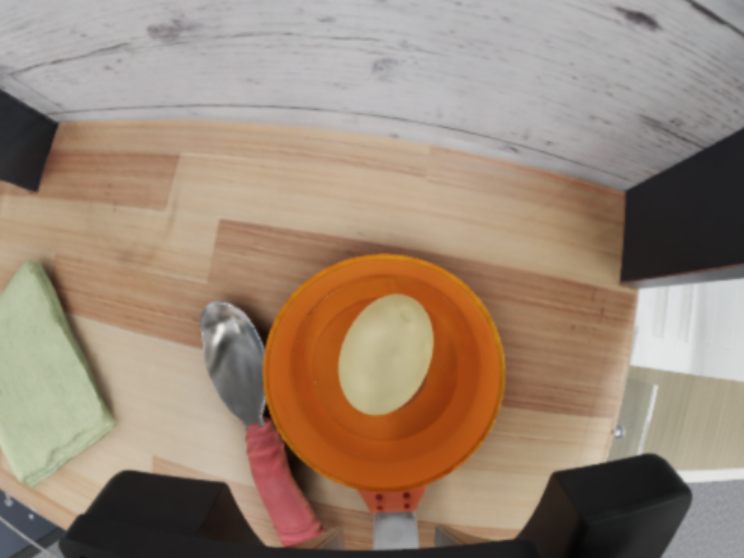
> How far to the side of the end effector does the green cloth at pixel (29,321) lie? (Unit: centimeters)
19.7cm to the left
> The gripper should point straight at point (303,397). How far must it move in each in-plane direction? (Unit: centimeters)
3.7cm to the left; 4.1cm up
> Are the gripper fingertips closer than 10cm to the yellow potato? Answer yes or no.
yes
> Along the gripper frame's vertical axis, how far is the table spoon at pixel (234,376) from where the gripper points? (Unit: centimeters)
5.0cm up
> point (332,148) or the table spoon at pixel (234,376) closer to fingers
the table spoon
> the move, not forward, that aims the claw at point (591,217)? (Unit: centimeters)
9.5cm to the right; 11.7cm up
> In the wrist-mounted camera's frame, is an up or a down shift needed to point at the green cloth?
up
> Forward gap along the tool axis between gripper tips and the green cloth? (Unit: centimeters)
4.6cm
